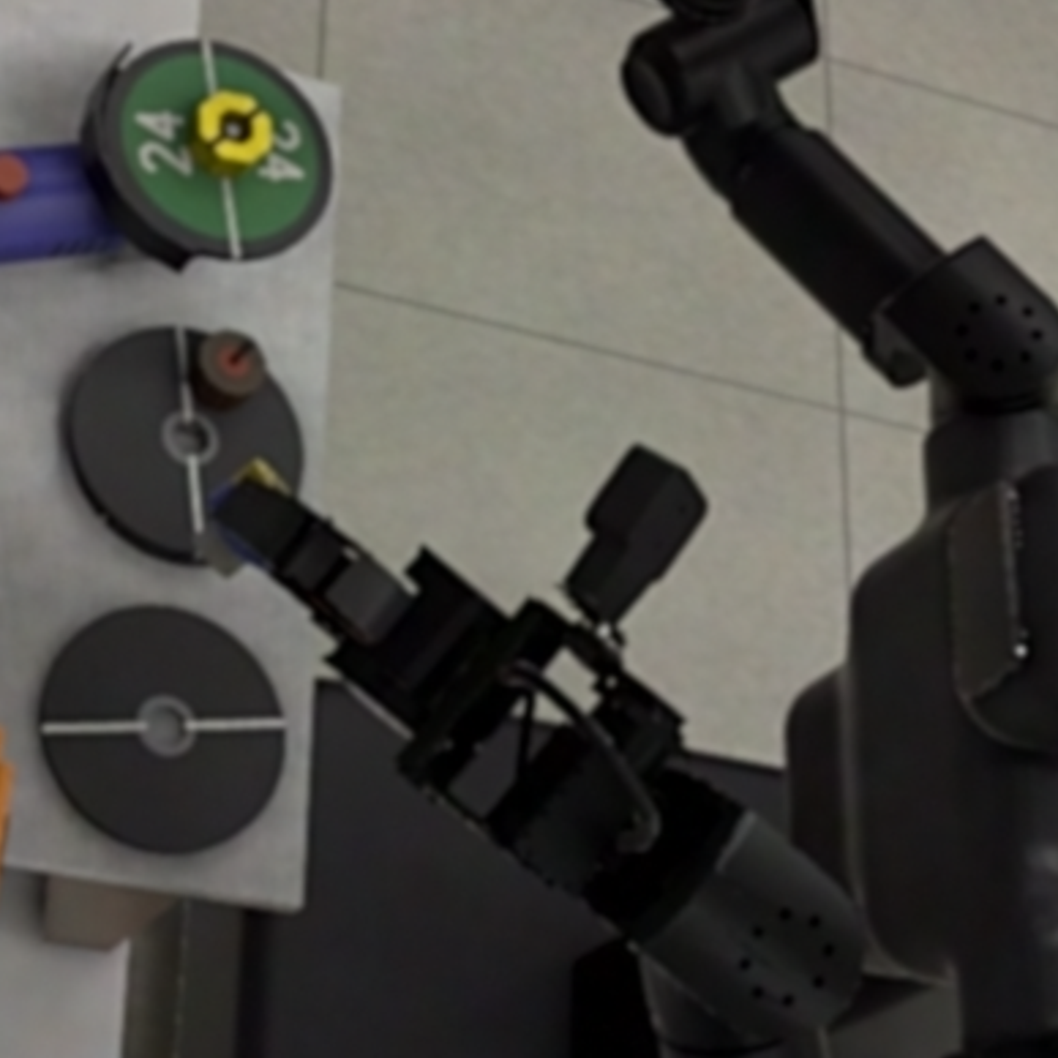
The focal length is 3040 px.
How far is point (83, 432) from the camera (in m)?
1.680
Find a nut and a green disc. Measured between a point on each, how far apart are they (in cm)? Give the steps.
Nut: at (246, 156), depth ≈ 169.3 cm
Green disc: at (167, 178), depth ≈ 169.2 cm
Gap across the image ≈ 4.6 cm
Depth gap = 169.3 - 169.2 = 0.1 cm
Total distance = √(gap across the image² + depth gap²) = √(4.6² + 0.1²) = 4.6 cm
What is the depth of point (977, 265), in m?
1.899
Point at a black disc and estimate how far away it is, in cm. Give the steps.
Location: (219, 696)
Edge pixels: (70, 638), (253, 820)
Apparent size = √((253 - 70)² + (820 - 638)²) = 258 px
True size ≈ 13.9 cm
Depth = focal length · true size / apparent size = 3040 · 13.9 / 258 = 163.8 cm
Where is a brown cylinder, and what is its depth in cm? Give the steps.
Location: (219, 377)
Edge pixels: (199, 347), (253, 393)
Apparent size = √((253 - 199)² + (393 - 347)²) = 71 px
True size ≈ 4.0 cm
Depth = focal length · true size / apparent size = 3040 · 4.0 / 71 = 171.3 cm
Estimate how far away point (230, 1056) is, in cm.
237.2
